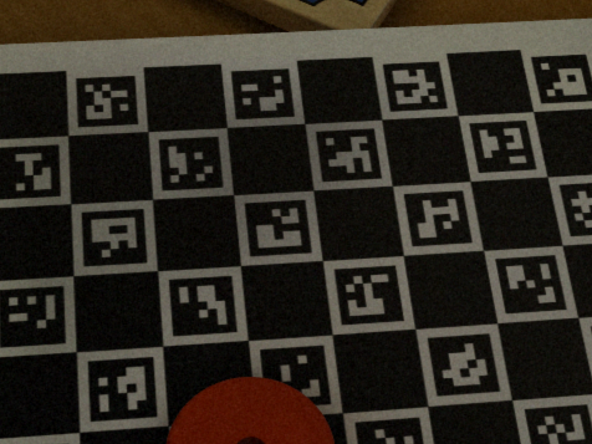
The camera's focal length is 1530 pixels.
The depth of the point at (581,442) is 13.8 in.
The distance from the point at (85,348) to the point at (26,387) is 0.6 in.
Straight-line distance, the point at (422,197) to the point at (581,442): 2.9 in.
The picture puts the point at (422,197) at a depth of 15.1 in.
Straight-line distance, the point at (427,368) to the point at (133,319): 2.8 in.
